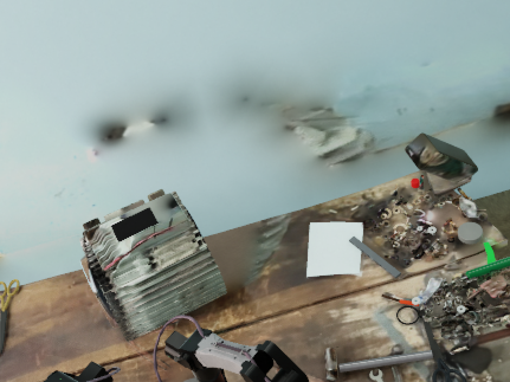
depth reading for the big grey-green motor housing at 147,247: 2.3 m.
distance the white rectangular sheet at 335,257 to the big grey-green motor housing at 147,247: 0.6 m.
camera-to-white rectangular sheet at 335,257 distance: 2.5 m.
